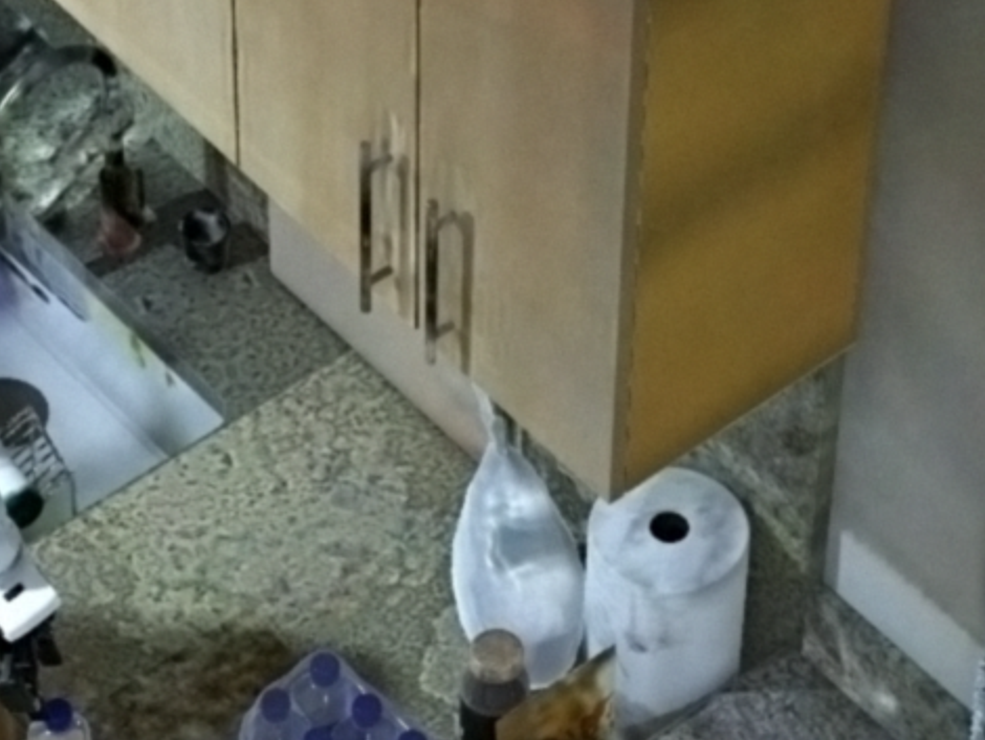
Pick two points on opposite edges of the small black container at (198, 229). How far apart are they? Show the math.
Actual span: about 7.5 cm
Opposite edges: (204, 208), (204, 274)
Apparent span = 274 - 208 = 66 px
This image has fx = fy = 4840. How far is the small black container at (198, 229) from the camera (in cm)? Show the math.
Distance = focal length * actual span / apparent span = 4840 * 7.5 / 66 = 550.0 cm
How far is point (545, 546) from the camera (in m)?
4.95
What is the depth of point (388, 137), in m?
4.47
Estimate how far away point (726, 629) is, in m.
4.87
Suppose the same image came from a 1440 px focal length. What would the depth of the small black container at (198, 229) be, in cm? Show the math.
Distance = focal length * actual span / apparent span = 1440 * 7.5 / 66 = 163.6 cm
